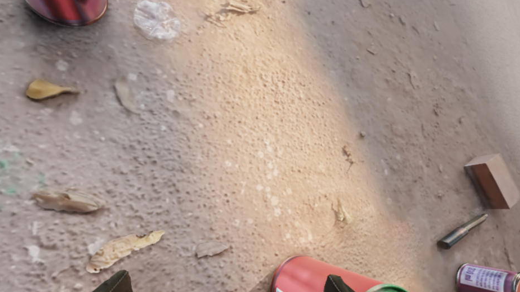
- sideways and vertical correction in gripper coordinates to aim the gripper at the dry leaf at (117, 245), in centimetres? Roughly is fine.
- Left by 12 cm, down by 7 cm
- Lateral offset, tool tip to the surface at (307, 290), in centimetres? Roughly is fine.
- Right by 7 cm
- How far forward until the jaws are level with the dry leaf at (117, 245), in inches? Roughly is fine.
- 4 in
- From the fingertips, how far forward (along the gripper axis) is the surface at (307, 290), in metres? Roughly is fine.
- 0.07 m
